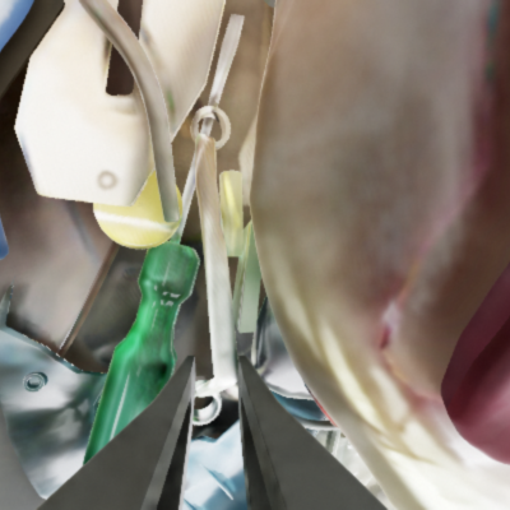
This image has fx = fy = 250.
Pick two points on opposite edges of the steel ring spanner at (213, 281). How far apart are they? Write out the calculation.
Physical span ≈ 14.5 cm
Endpoints: (212, 106), (215, 416)
Apparent span = √((215 − 212)² + (416 − 106)²) = 310 px
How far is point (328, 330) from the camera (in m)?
0.065
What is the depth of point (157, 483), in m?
0.048
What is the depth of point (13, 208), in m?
0.101
